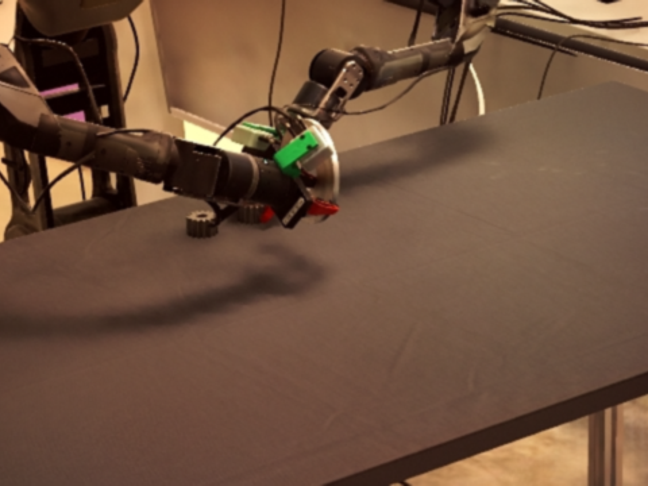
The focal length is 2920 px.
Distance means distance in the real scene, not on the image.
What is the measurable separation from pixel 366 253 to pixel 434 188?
10.61 inches

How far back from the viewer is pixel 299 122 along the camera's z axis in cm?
370.5

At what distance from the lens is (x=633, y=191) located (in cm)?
405.3

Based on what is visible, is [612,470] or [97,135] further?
[612,470]

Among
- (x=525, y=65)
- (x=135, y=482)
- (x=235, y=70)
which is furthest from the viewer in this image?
(x=235, y=70)

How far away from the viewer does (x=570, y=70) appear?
498.4cm

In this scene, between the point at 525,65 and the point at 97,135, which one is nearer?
the point at 97,135

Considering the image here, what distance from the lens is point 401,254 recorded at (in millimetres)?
3842

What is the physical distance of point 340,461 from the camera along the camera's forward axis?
323.9 centimetres

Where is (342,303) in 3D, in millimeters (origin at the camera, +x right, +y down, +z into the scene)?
(23, 76, 3685)

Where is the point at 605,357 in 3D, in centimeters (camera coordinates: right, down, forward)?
(33.8, 13.7, 349.9)

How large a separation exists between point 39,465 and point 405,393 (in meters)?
0.448

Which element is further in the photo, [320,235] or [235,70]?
[235,70]

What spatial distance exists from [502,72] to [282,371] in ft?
5.756

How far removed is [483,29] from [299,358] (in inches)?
31.45

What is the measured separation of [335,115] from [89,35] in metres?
0.487

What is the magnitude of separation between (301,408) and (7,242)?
703mm

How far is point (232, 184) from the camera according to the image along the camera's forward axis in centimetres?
361.8

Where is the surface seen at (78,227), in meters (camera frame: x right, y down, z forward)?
(-0.333, -0.021, 3.971)

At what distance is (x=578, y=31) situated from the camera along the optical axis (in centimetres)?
530.3

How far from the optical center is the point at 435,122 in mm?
5346

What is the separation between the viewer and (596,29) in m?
5.285

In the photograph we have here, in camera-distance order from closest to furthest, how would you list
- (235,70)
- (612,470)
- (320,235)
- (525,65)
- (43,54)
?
(320,235), (43,54), (612,470), (525,65), (235,70)
